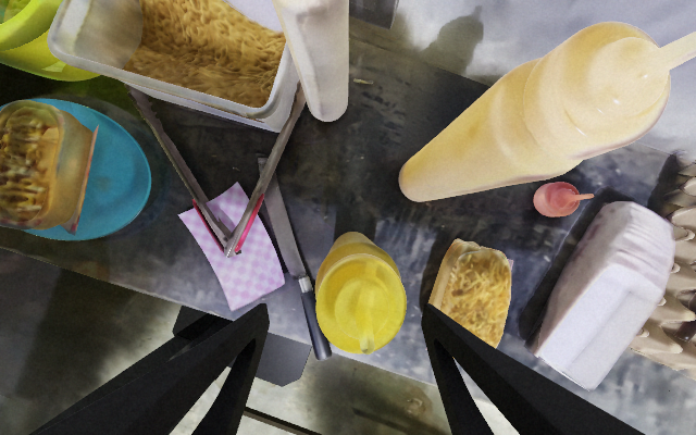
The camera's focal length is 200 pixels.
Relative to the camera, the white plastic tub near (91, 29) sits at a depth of 244 mm.
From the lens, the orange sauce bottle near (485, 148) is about 128 mm away.
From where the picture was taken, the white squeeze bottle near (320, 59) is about 192 mm away.
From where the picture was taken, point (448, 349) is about 76 mm away.
